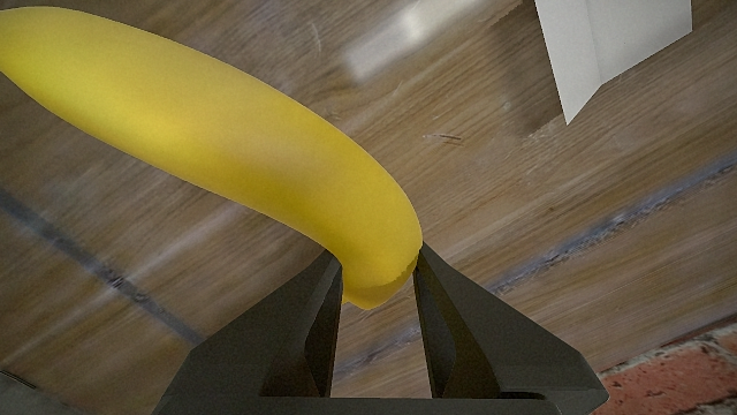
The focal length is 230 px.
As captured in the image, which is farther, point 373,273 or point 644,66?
point 644,66

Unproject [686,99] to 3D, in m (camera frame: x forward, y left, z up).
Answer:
(0.224, -0.308, 0.104)

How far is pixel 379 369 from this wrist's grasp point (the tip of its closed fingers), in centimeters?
30.3

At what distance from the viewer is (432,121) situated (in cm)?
21.6

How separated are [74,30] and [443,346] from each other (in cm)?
13.5

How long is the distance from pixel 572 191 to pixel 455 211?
0.425 feet

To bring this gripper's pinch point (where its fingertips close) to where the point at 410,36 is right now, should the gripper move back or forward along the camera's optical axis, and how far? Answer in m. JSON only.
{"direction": "forward", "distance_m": 0.071}

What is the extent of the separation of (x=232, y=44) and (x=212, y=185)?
18.7cm

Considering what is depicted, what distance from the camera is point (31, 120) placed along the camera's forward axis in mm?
194

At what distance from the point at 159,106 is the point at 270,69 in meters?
0.173

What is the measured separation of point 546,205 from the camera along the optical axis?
0.255 m

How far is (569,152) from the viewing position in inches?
9.26

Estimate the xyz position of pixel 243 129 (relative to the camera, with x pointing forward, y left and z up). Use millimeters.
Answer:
(55, 30, 18)

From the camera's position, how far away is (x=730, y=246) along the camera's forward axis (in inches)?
11.56

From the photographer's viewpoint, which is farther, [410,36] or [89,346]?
[89,346]

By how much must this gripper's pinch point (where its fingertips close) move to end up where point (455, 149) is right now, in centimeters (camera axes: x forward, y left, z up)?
(10.7, -8.0, 7.6)

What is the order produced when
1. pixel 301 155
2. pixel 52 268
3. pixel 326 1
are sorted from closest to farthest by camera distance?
pixel 301 155
pixel 326 1
pixel 52 268

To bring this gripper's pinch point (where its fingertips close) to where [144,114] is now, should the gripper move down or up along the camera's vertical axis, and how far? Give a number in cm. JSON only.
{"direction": "up", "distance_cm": 4.0}

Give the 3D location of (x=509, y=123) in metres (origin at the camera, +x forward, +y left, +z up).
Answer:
(0.221, -0.135, 0.080)

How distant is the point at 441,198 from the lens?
244 millimetres

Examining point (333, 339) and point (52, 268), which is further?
point (52, 268)

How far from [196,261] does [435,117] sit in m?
0.290

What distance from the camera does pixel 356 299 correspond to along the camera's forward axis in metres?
0.115

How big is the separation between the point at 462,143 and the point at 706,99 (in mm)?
241

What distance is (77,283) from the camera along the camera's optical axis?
0.252 m

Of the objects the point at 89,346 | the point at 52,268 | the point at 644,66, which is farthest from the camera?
the point at 89,346

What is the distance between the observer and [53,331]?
273mm
